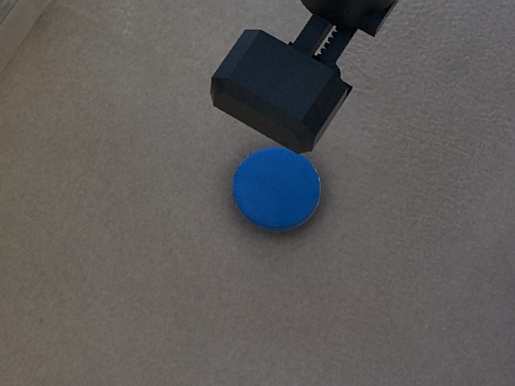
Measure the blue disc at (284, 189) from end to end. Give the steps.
Real size ≈ 5.4 cm
Edge pixels: (232, 189), (320, 189)
Size in pixels = 320 − 232 = 88 px
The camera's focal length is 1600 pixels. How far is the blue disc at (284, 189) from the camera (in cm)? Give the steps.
Distance = focal length × real size / size in pixels = 1600 × 5.4 / 88 = 98.2 cm
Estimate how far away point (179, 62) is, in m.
1.03
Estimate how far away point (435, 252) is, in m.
0.96
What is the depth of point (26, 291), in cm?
97.3
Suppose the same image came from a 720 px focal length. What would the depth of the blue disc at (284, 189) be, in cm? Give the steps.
Distance = focal length × real size / size in pixels = 720 × 5.4 / 88 = 44.2 cm
